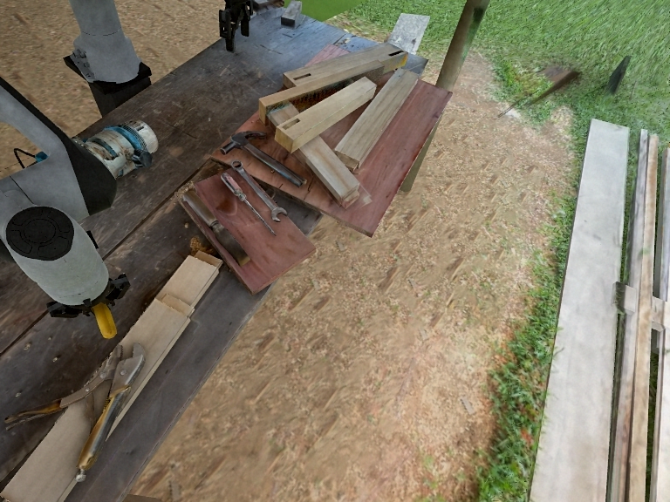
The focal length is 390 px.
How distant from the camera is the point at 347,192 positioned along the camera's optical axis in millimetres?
1042

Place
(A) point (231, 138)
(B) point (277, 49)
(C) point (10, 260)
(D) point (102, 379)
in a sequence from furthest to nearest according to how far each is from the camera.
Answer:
1. (B) point (277, 49)
2. (A) point (231, 138)
3. (D) point (102, 379)
4. (C) point (10, 260)

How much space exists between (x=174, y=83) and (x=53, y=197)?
900mm

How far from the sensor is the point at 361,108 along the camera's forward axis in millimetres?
1316

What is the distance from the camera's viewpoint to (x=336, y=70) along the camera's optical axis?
133.2 cm

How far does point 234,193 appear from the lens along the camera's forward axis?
1000 mm

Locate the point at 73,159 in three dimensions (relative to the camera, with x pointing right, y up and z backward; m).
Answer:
(-0.374, 0.130, -0.559)

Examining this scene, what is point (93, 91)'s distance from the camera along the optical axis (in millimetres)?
1290

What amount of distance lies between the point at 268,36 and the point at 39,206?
1.308m

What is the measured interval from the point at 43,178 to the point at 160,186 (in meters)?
0.514

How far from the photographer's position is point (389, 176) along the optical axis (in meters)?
1.155

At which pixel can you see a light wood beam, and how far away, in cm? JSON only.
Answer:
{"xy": [308, 154], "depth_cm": 109.9}

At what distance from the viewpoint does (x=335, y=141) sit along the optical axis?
1.207 meters

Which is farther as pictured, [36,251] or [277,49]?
[277,49]

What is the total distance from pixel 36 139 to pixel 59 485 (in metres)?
0.541

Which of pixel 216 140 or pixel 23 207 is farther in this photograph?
pixel 216 140

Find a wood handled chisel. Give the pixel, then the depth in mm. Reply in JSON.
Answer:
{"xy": [188, 188], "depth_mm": 952}

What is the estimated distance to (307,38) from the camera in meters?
1.560

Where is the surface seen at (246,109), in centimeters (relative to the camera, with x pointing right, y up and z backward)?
(-28.7, 46.0, -126.7)
